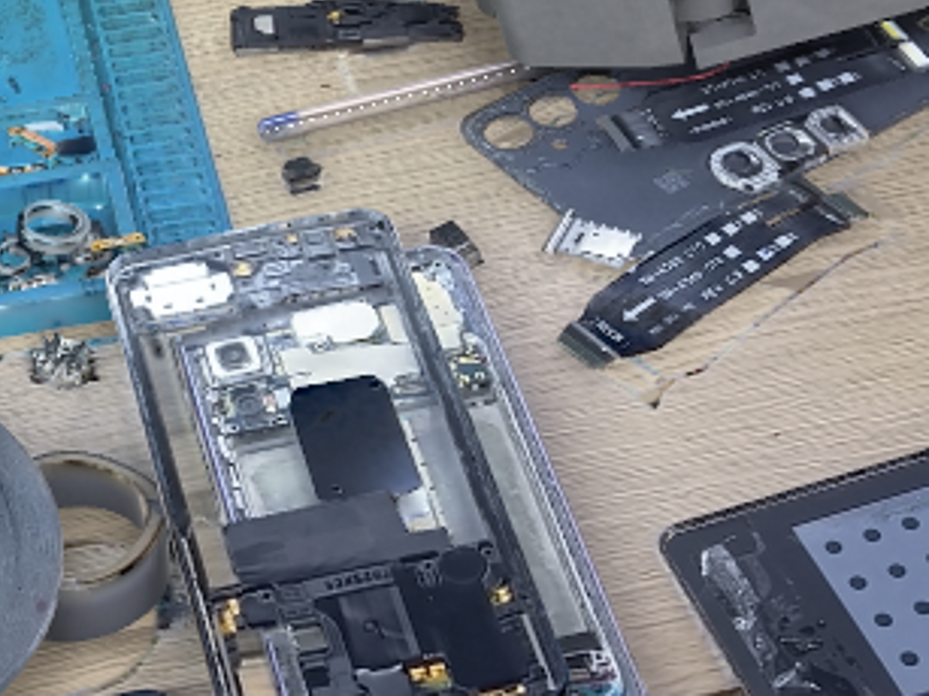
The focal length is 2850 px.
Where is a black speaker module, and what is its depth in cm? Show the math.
Position in the image: (301, 34)
Endpoints: (230, 32), (459, 15)
Size in pixels = √((459 - 230)² + (32 - 15)²) = 230 px
True size ≈ 6.7 cm
Distance = focal length × true size / size in pixels = 2850 × 6.7 / 230 = 83.0 cm
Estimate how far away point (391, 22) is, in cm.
83.5
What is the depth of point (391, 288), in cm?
72.9
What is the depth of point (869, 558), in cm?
67.3
